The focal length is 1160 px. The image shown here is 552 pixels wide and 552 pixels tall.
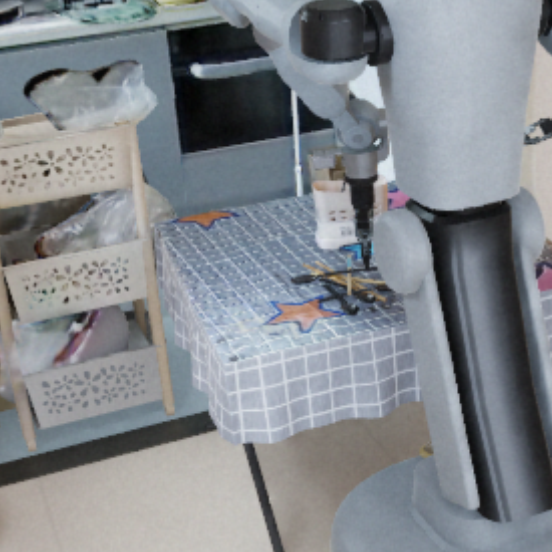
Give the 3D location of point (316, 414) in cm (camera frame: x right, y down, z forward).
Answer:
(7.6, 26.1, 218.5)

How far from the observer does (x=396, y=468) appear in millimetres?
2255

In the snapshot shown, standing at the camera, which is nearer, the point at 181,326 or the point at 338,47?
the point at 338,47

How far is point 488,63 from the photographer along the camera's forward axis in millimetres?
1743

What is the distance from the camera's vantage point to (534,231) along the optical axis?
1940 mm

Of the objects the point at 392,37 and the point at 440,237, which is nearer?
the point at 392,37

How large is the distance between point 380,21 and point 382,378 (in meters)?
0.74

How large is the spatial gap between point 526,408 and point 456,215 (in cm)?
35.5

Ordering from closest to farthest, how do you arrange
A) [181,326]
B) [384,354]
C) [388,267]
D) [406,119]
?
[406,119] → [388,267] → [384,354] → [181,326]

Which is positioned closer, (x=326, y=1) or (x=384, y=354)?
(x=326, y=1)

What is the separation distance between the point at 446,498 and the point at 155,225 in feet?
3.65

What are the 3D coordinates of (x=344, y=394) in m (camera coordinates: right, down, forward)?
(0.129, 0.224, 2.193)

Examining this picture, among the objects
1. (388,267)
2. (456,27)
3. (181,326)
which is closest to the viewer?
(456,27)

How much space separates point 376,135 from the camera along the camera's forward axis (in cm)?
223.1

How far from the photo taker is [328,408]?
2.19 meters

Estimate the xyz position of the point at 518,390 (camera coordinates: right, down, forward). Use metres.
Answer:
(0.410, 0.193, 1.947)

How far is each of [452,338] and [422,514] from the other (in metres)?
0.36

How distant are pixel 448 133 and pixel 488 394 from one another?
452 millimetres

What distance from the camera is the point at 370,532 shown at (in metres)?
2.08

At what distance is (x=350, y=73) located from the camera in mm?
1749

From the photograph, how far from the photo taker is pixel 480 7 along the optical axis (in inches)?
67.11

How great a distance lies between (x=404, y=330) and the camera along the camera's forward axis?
218.6 cm

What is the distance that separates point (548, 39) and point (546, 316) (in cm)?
63.1
